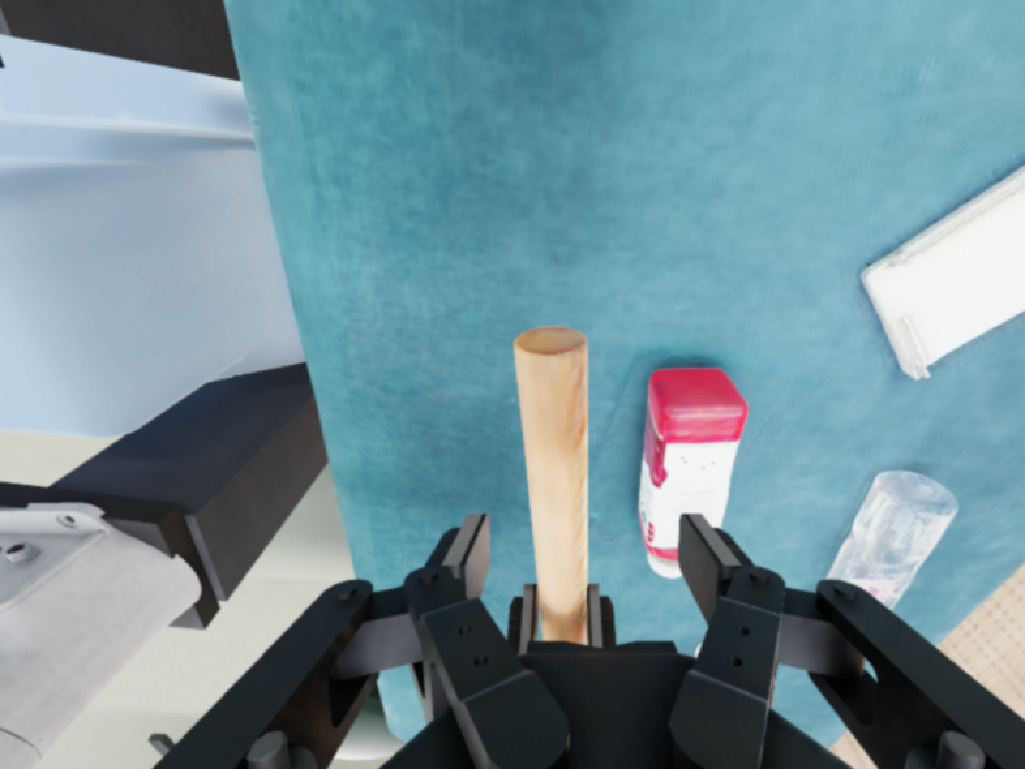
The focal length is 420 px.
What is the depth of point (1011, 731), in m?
0.067
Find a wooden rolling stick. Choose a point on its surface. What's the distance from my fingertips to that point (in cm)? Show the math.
Where the fingertips would meet: at (584, 539), depth ≈ 15.5 cm
Wooden rolling stick: at (554, 383), depth ≈ 14.0 cm
Ahead = object depth − fingertip depth = 14.0 − 15.5 = -1.5 cm
Right of the fingertips ≈ -1.1 cm
Down from the fingertips ≈ -5.6 cm
Straight-line distance = √(ahead² + right² + down²) = √((-1.5)² + (-1.1)² + (-5.6)²) = 5.9 cm
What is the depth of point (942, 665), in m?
0.080
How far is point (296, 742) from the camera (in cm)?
7.5
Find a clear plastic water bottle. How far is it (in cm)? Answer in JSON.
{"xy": [883, 557], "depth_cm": 36.2}
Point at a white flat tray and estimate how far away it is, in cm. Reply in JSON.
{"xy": [976, 261], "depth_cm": 27.2}
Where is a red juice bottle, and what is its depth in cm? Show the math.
Pixel: (670, 480)
Opposite edges: (643, 463), (731, 471)
Size in pixels = √((731 − 643)² + (471 − 463)²) = 88 px
Actual size ≈ 6.6 cm
Depth = focal length × actual size ÷ size in pixels = 420 × 6.6 ÷ 88 = 31.5 cm
